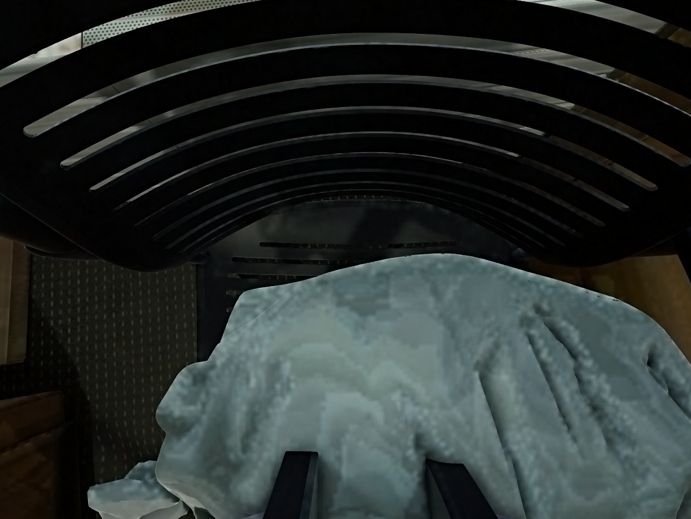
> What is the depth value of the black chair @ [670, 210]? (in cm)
23.1 centimetres
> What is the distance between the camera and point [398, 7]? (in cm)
17.6 centimetres
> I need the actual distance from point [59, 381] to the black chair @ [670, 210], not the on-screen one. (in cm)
129.4 centimetres
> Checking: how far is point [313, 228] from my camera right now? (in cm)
50.6 centimetres
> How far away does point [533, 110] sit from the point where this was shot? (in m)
0.218 metres
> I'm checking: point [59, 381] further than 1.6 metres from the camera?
no
